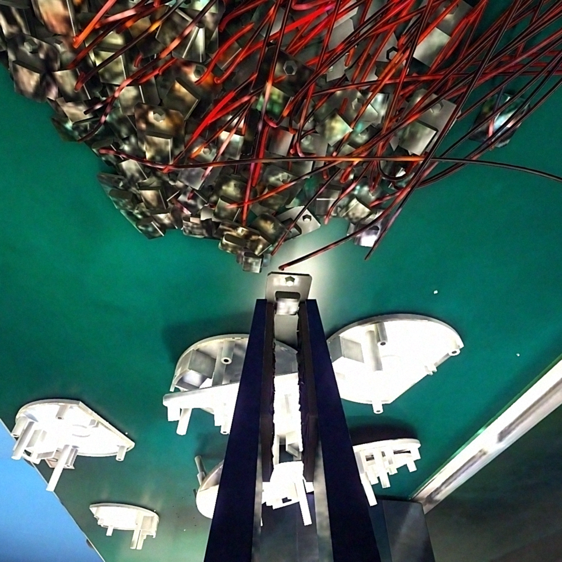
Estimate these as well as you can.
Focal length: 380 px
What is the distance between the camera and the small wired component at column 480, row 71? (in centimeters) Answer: Roughly 7.8 centimeters
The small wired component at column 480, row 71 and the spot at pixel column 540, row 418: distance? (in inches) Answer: Roughly 11.0 inches
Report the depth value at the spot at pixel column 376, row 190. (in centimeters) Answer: Roughly 13.9 centimeters
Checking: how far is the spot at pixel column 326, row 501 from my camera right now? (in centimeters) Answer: Roughly 7.2 centimeters
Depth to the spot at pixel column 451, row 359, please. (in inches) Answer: Roughly 8.8 inches
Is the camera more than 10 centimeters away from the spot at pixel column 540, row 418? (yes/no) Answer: Yes
